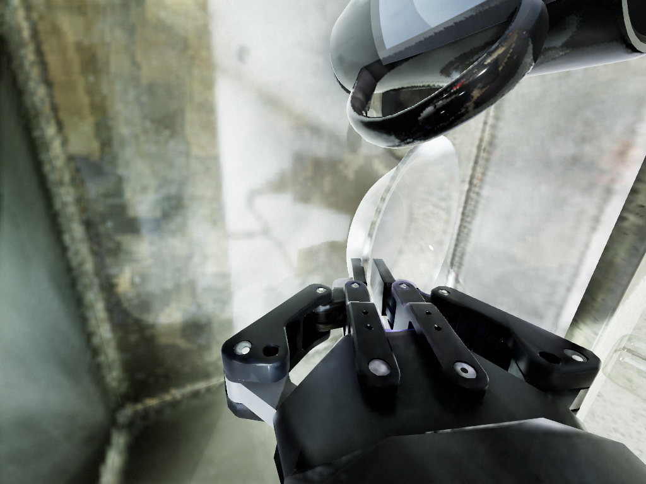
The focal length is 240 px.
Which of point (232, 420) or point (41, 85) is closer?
point (41, 85)

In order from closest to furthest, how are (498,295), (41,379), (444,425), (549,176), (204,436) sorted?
1. (444,425)
2. (41,379)
3. (204,436)
4. (549,176)
5. (498,295)

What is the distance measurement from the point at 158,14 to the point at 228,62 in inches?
1.55

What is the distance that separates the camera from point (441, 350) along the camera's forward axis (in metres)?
0.078

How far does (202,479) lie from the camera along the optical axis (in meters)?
0.161

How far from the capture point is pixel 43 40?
0.122 m

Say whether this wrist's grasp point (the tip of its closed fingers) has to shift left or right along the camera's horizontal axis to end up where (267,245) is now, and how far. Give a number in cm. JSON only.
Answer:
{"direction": "left", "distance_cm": 7.8}

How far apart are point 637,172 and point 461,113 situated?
0.785ft

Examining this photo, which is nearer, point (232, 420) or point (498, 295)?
point (232, 420)

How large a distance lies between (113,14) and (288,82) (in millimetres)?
100

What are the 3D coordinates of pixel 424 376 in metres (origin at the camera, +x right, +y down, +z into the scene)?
(0.031, 0.042, 0.075)

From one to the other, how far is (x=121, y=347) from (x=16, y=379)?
92mm

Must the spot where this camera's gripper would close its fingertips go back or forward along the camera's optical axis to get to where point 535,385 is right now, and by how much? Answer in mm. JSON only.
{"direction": "back", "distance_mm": 90}

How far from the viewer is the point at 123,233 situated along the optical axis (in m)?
0.161

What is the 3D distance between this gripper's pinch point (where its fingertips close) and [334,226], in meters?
0.078

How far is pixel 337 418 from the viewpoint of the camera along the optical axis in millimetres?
63

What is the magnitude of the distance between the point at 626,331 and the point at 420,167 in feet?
0.995

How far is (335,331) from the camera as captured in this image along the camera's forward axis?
11.09 inches

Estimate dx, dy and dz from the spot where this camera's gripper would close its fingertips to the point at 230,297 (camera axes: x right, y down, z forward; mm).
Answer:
(-110, 27, 39)

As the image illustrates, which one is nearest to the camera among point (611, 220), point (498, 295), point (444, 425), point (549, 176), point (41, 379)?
point (444, 425)

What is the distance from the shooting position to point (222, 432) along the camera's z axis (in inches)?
7.44

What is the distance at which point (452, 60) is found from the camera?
108 millimetres

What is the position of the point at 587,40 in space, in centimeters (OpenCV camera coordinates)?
(8.1, -6.2, 7.5)

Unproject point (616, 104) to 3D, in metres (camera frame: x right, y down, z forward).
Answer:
(0.245, -0.115, 0.203)

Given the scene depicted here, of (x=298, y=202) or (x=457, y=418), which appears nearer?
(x=457, y=418)

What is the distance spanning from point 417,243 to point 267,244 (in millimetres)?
173

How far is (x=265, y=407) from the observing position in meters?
0.074
